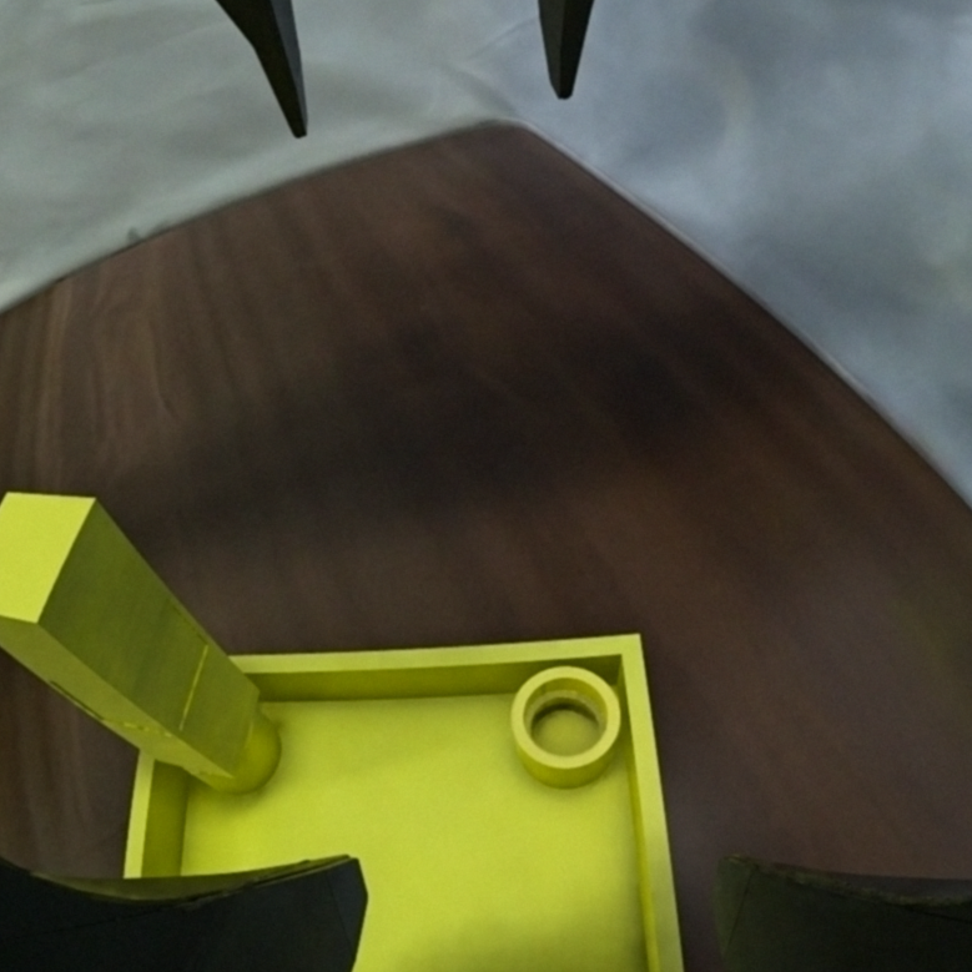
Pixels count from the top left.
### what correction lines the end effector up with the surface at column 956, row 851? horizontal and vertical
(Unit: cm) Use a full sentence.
In the plane normal to the approach direction, the tool must move to align with the surface at column 956, row 851 by 14.1 cm right and 8.2 cm down.

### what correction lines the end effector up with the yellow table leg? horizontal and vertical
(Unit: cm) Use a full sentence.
In the plane normal to the approach direction, the tool must move to align with the yellow table leg by 9.4 cm left and 3.4 cm up.

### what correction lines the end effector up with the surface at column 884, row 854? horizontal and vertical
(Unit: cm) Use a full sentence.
In the plane normal to the approach direction, the tool must move to align with the surface at column 884, row 854 by 11.3 cm right and 8.1 cm down.

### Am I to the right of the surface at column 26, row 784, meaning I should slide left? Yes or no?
yes

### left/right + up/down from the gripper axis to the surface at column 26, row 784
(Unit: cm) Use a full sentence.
Aligning the claw with the surface at column 26, row 784 in the end effector's frame takes 20.3 cm left and 8.0 cm down.

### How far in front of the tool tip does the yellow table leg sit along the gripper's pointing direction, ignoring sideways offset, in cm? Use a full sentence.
Only counting the approach direction, the yellow table leg is forward of the fingertip plane by 1.6 cm.

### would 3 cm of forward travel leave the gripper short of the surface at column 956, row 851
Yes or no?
yes

